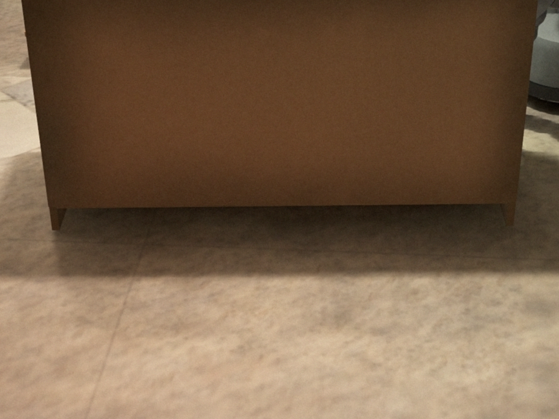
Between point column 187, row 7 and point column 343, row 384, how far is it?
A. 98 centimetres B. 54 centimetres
A.
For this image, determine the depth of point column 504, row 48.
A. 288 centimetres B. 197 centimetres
A.
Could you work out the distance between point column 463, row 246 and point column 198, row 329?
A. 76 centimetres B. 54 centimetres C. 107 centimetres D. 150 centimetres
A.
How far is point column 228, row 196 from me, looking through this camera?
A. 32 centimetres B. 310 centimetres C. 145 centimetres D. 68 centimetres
B.
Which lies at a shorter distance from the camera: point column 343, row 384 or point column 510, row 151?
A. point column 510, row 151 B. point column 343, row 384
B.
